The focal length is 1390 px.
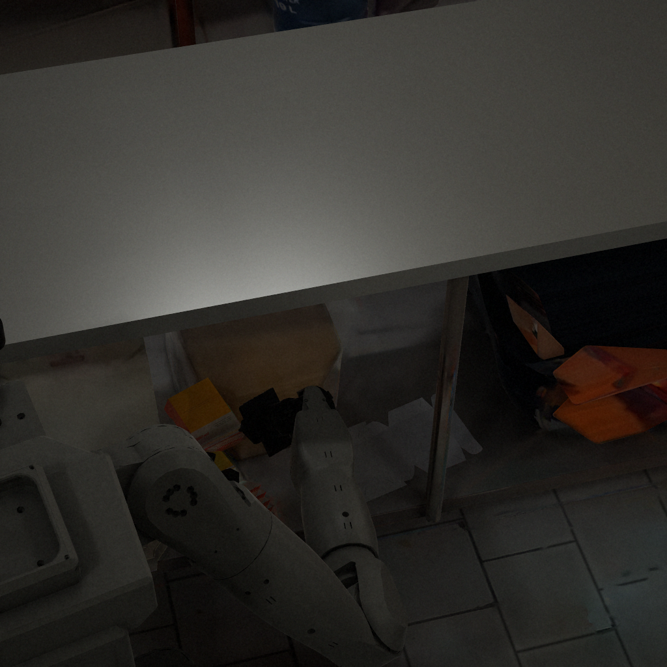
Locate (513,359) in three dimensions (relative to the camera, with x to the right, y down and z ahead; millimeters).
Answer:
(350, 50, 2705)

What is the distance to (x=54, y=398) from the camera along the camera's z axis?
2533 millimetres

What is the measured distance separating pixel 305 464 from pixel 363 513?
0.129 m

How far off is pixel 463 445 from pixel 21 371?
34.16 inches

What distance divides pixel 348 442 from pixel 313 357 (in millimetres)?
505

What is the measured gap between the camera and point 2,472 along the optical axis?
4.690ft

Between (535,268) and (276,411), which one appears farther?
(535,268)

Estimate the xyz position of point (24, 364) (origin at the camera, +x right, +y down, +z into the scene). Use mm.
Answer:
(-576, 58, 2595)

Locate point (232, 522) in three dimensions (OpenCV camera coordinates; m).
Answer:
(-0.125, 0.233, 1.720)

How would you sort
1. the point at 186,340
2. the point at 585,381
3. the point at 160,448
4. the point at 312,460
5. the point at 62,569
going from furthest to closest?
the point at 186,340, the point at 585,381, the point at 312,460, the point at 160,448, the point at 62,569

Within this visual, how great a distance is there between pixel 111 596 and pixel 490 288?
1437 mm

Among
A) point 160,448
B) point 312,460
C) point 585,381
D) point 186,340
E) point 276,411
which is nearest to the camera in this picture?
point 160,448

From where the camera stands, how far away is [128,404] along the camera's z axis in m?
2.523

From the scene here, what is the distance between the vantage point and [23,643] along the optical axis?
4.610 ft

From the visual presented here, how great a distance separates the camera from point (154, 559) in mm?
2496

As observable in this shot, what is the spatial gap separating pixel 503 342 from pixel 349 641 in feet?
2.901

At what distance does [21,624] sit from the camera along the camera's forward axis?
4.564ft

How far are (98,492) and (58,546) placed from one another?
74mm

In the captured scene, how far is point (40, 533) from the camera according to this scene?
1.436m

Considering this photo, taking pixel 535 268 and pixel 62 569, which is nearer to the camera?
pixel 62 569

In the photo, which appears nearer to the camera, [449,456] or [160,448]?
[160,448]

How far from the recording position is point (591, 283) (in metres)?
2.513

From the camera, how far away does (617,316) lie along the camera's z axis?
2.595m
